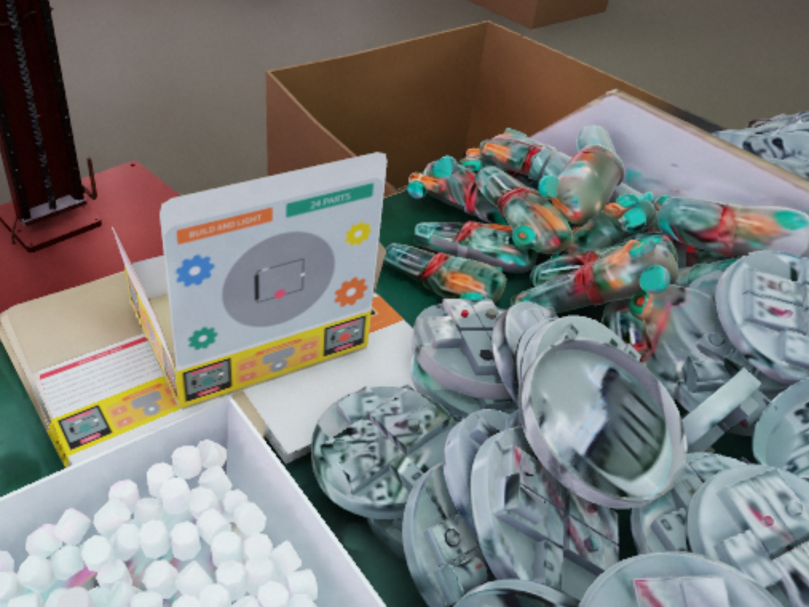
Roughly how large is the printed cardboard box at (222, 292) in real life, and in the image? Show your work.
True span ≈ 22.0 cm
Edges: (135, 313), (384, 254)
Span in pixels = √((384 - 135)² + (313 - 254)²) = 256 px
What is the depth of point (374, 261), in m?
0.61
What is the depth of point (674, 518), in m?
0.48
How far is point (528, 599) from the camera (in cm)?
41.7
